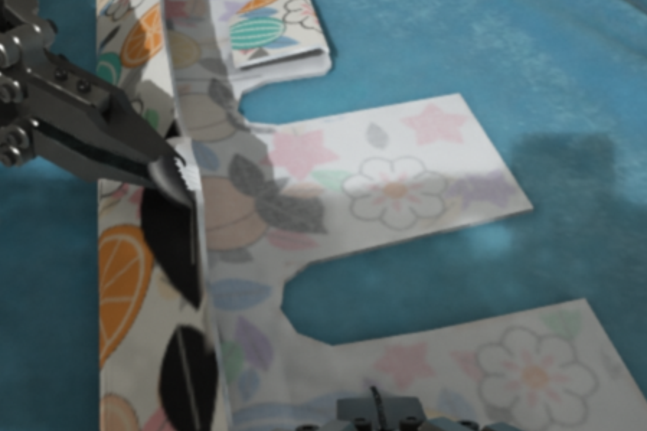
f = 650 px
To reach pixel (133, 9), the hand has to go left.
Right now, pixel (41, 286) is 15.5cm from the gripper tips.
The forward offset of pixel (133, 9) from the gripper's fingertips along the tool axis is 13.6cm.
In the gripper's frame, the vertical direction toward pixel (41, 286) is up.
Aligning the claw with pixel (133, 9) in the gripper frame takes 12.1cm left and 16.8cm up.
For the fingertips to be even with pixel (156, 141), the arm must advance 1.6cm.
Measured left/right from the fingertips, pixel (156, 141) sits 7.8cm left.
